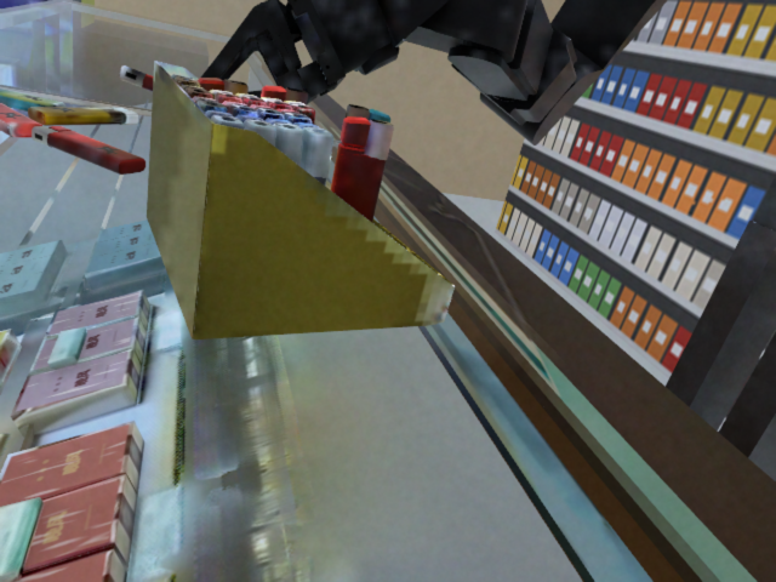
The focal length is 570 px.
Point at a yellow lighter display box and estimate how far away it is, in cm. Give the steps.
Location: (273, 215)
Edge pixels: (189, 330), (311, 175)
Apparent size = √((311 - 189)² + (330 - 175)²) = 197 px
Actual size ≈ 7.4 cm
Distance = focal length × actual size / apparent size = 570 × 7.4 / 197 = 21.4 cm
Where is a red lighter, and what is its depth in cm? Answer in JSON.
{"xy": [126, 73], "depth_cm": 39.9}
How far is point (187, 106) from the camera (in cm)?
21.8
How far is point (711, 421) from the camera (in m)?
0.777
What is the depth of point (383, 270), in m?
0.246
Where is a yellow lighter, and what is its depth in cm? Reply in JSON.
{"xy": [70, 113], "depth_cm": 44.2}
